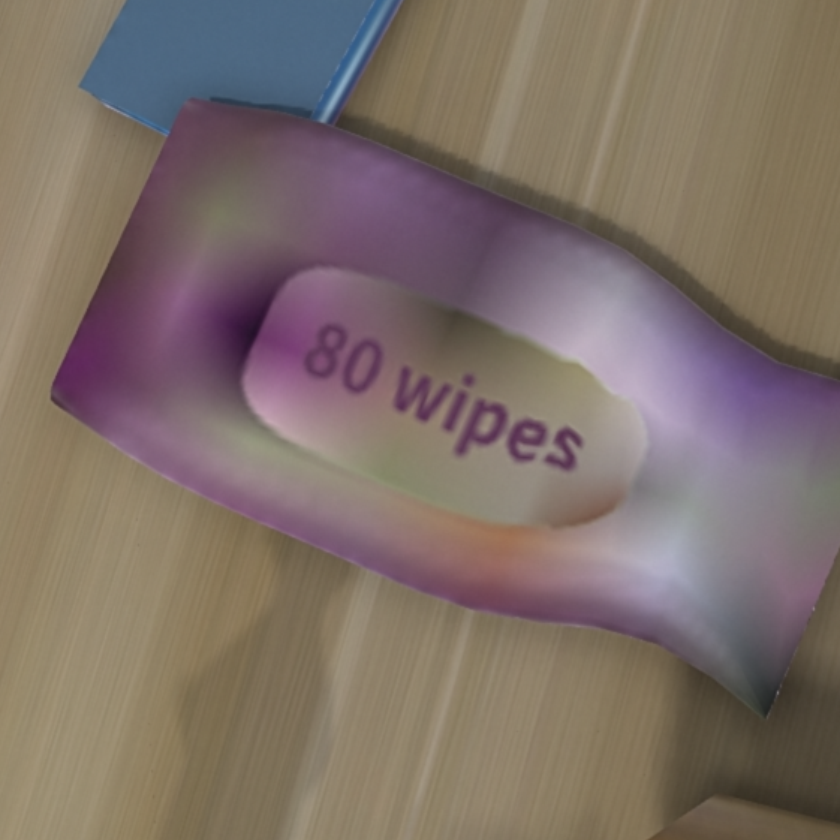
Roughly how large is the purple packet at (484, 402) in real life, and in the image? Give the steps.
Real size ≈ 22.4 cm
Edges: (116, 245), (836, 554)
Size in the image = √((836 - 116)² + (554 - 245)²) = 784 px
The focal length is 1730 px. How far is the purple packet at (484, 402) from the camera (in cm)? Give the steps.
Depth = focal length × real size / size in the image = 1730 × 22.4 / 784 = 49.4 cm
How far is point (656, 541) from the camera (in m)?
0.452
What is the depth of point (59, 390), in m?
0.534
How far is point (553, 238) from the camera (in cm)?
47.9
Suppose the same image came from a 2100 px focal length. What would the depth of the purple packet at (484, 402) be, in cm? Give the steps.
Depth = focal length × real size / size in the image = 2100 × 22.4 / 784 = 60.0 cm
